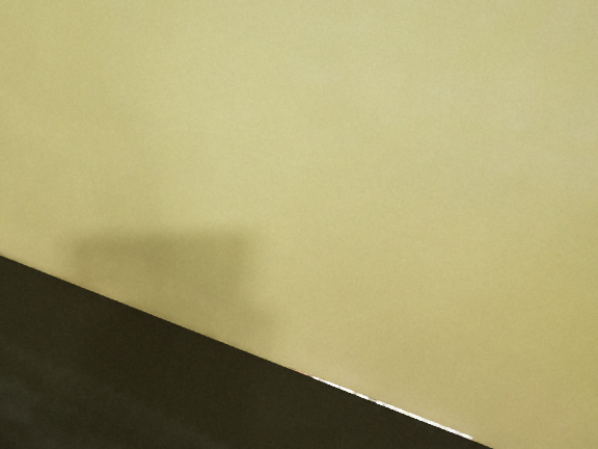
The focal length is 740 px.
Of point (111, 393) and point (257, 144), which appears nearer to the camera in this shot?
point (257, 144)

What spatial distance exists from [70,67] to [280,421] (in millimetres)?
229

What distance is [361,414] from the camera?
0.44 metres

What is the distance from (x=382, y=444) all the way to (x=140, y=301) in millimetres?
183

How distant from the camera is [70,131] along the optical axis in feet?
1.37

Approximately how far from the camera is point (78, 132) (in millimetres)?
415

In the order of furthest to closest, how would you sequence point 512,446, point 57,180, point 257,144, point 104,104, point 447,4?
point 57,180 > point 512,446 > point 104,104 > point 257,144 > point 447,4

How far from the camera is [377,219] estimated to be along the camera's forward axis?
361mm

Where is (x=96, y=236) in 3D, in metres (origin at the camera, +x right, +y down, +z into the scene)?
(-0.129, 0.008, 0.469)

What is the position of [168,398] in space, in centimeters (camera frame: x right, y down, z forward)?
(-7.7, 10.3, 43.9)

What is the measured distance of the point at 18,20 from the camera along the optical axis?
38.2 cm

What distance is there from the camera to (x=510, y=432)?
0.41 meters

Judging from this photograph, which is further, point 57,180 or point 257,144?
point 57,180

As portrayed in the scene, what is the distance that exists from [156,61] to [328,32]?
9.5cm

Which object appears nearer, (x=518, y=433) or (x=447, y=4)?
(x=447, y=4)

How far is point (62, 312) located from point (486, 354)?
0.890 feet

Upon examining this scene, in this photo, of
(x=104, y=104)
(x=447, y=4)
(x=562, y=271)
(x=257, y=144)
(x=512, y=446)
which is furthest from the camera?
(x=512, y=446)

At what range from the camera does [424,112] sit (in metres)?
0.31

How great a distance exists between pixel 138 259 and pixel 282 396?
12.3 centimetres

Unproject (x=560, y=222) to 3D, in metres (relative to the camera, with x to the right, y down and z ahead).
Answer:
(0.112, -0.001, 0.318)

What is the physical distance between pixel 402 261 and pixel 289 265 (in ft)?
0.22

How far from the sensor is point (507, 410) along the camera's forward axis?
404 mm

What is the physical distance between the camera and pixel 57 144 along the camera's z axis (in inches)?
16.91
